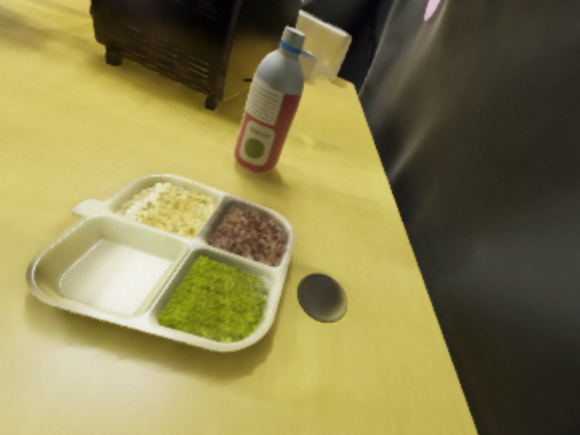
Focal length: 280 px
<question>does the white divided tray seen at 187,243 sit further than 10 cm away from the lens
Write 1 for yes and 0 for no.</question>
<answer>1</answer>
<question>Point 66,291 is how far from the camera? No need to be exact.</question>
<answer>24 cm.</answer>
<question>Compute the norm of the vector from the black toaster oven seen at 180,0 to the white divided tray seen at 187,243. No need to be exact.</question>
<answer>39 cm.</answer>
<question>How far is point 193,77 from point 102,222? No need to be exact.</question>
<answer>33 cm.</answer>
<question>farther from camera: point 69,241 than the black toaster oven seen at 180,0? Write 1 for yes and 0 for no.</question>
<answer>0</answer>
